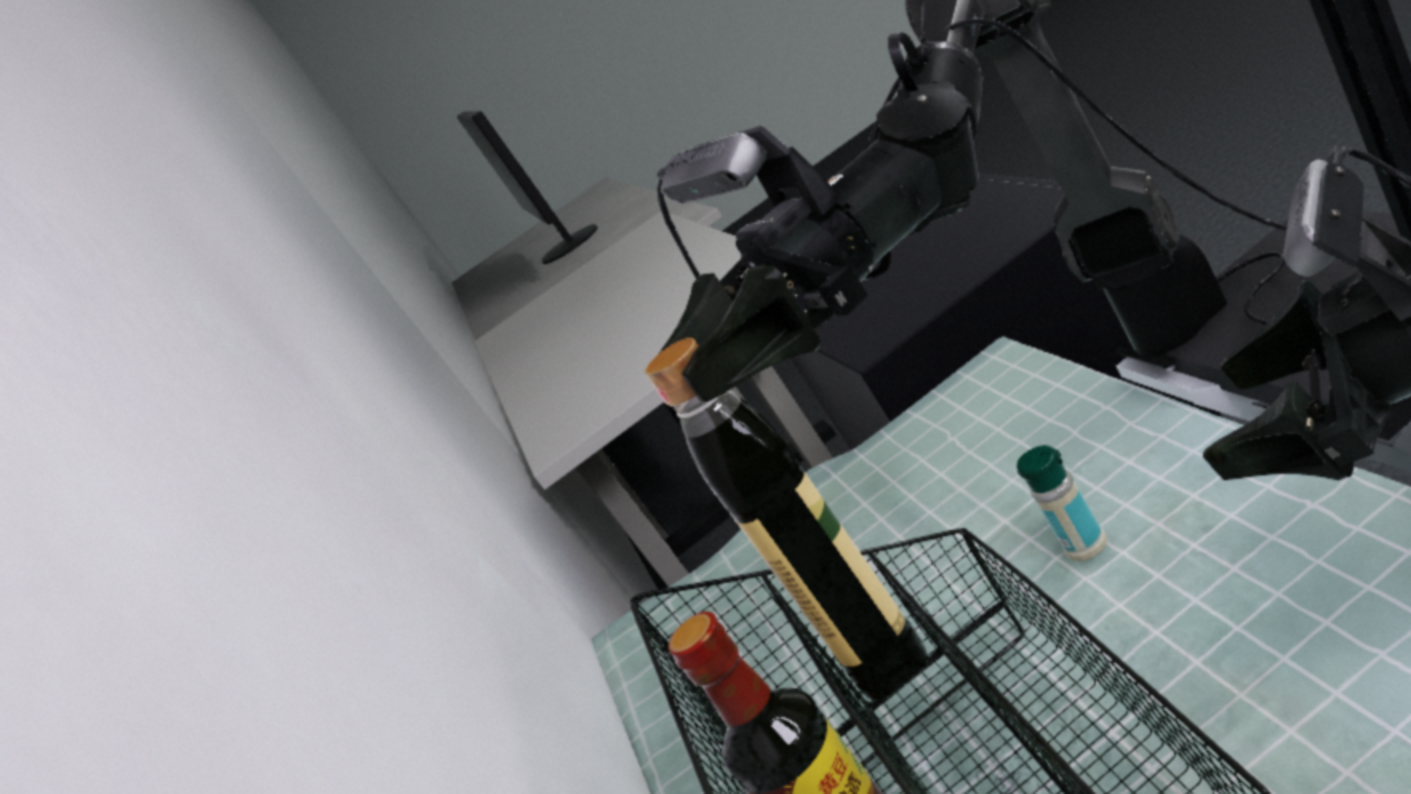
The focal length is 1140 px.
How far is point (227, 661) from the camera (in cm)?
43.4
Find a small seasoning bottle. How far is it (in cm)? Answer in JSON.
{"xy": [1074, 519], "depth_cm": 94.1}
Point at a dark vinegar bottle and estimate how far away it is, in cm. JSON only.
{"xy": [808, 553], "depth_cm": 63.9}
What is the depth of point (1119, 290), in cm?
107.1
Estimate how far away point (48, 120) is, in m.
0.719
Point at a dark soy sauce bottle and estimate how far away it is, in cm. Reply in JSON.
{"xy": [763, 730], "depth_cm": 63.6}
